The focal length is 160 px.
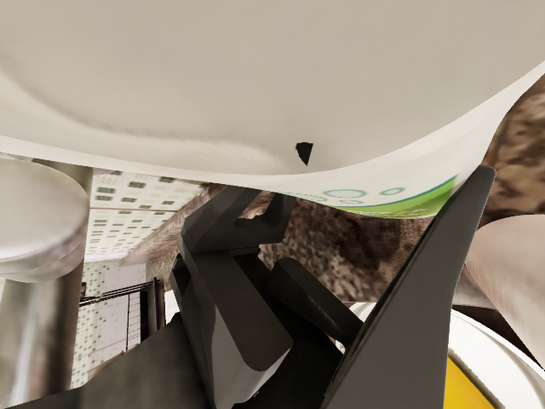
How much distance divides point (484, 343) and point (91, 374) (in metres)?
0.722

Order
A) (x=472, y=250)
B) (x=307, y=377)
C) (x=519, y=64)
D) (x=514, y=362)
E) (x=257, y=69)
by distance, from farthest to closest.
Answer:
1. (x=514, y=362)
2. (x=472, y=250)
3. (x=307, y=377)
4. (x=257, y=69)
5. (x=519, y=64)

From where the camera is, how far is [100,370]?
38.3 cm

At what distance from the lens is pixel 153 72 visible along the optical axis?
4.0 centimetres

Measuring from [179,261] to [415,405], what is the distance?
96 millimetres

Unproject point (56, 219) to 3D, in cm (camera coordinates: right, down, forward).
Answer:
(-4.7, 0.3, 3.6)

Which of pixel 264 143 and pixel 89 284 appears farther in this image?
pixel 89 284

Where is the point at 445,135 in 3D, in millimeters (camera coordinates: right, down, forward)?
(15, -6, 14)

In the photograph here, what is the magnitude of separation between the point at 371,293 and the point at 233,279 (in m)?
0.132

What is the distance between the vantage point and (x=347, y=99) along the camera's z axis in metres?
0.062

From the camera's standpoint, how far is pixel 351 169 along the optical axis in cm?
1.7

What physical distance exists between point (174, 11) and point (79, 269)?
0.117m

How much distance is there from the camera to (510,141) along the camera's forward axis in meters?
0.100

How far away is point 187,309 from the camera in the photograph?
0.234 feet

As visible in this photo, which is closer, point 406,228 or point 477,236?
point 477,236

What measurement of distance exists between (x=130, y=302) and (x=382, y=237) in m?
1.615

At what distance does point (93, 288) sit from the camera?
1043mm

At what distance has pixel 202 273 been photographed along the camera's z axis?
2.63 inches

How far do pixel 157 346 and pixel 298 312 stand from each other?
0.208ft

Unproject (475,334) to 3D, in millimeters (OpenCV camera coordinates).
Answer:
(240, 153, 193)

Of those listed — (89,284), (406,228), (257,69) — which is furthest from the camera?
(89,284)

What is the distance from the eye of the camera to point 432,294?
0.112 ft

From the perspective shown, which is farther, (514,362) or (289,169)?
(514,362)
